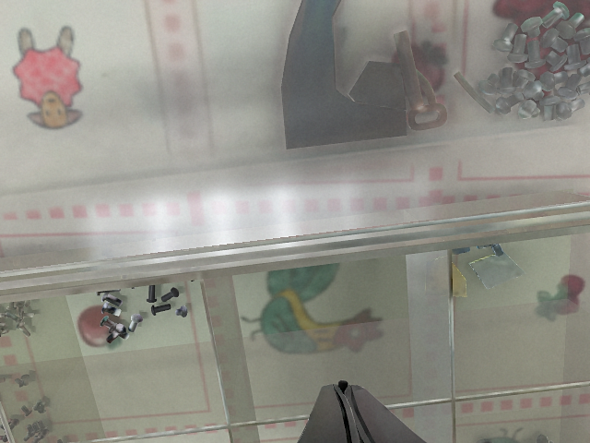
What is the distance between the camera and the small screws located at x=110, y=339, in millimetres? 158
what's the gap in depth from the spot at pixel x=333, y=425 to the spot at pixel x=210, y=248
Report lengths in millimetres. 33
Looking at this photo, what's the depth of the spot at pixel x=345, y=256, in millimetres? 107
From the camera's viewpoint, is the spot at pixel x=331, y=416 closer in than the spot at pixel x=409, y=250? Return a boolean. true
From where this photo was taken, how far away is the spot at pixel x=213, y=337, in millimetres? 112
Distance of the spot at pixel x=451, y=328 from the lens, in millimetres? 114
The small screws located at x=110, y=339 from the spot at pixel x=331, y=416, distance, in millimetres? 104
